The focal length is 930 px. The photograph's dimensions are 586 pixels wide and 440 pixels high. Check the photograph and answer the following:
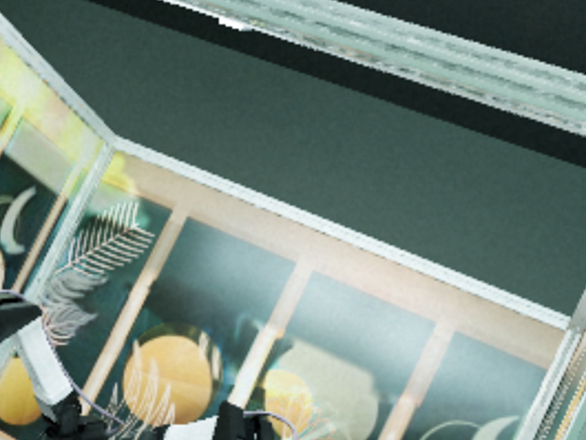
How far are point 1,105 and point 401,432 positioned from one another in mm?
1141

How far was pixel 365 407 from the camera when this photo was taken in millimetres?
2142

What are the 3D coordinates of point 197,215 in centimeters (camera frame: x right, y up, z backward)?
(-24.1, 1.2, -235.1)

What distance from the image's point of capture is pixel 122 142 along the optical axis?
240.3 cm

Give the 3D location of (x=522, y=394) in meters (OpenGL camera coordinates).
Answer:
(0.489, -0.380, -2.094)

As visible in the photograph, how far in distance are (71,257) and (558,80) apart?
59.25 inches

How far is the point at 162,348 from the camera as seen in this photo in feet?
7.43

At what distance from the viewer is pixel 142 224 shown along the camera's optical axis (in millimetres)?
2372

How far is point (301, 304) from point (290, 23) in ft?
3.76

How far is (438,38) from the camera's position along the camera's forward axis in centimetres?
123.1

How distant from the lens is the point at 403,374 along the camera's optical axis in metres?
2.15

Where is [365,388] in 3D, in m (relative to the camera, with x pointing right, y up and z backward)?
(0.163, -0.384, -2.155)

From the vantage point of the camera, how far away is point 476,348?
2.14 m

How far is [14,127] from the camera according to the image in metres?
2.04

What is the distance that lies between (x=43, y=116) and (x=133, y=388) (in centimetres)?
69.6

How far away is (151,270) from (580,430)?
1493mm

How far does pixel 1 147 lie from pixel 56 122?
0.20 metres

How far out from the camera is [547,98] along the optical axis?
3.625ft
